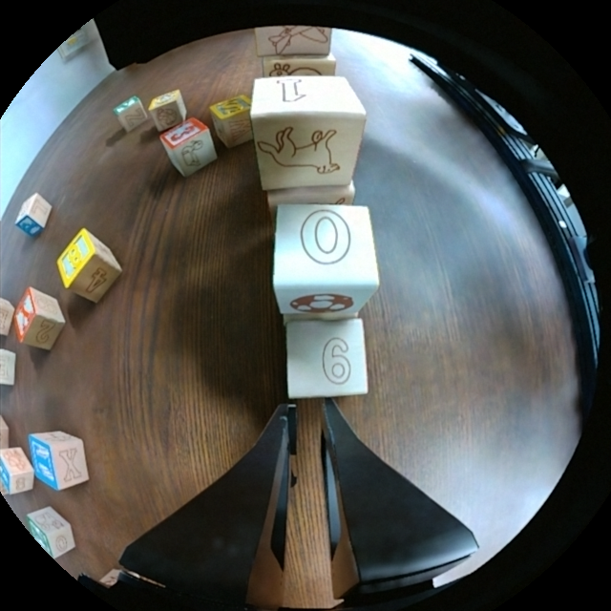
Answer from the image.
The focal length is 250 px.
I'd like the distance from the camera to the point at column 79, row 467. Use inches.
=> ~3.4in
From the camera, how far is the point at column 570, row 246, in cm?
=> ~13.1cm
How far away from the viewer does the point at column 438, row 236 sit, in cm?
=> ~14.4cm
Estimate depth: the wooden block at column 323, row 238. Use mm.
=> ~71mm
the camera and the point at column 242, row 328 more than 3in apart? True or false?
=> True
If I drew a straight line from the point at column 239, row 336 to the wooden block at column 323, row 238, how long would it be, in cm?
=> ~7.4cm
